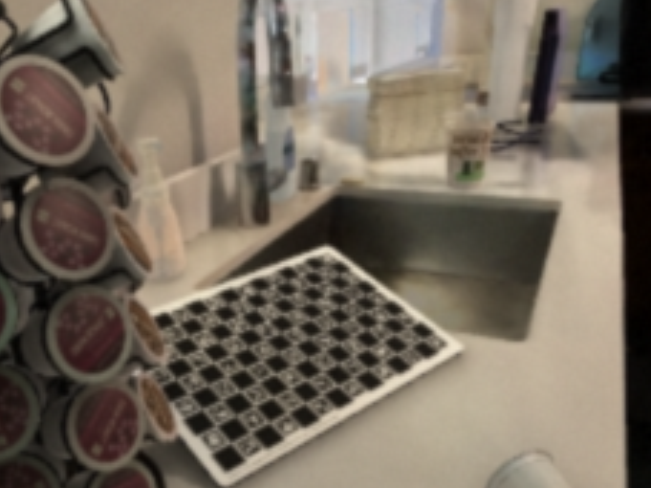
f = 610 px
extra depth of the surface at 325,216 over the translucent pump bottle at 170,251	445 millimetres
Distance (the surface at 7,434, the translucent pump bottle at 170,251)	525 millimetres
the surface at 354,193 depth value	1245 millimetres
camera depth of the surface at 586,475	466 millimetres
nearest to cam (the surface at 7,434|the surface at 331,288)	the surface at 7,434
